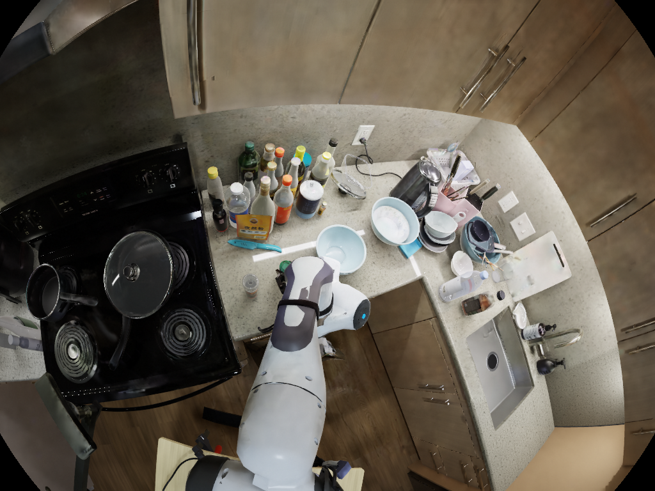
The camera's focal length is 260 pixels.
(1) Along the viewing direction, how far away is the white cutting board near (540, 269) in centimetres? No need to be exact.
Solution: 100 cm
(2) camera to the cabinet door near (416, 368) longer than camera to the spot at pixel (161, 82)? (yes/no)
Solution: yes
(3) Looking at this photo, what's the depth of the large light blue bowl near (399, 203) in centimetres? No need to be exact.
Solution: 107 cm
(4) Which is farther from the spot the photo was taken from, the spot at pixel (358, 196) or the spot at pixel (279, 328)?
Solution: the spot at pixel (358, 196)
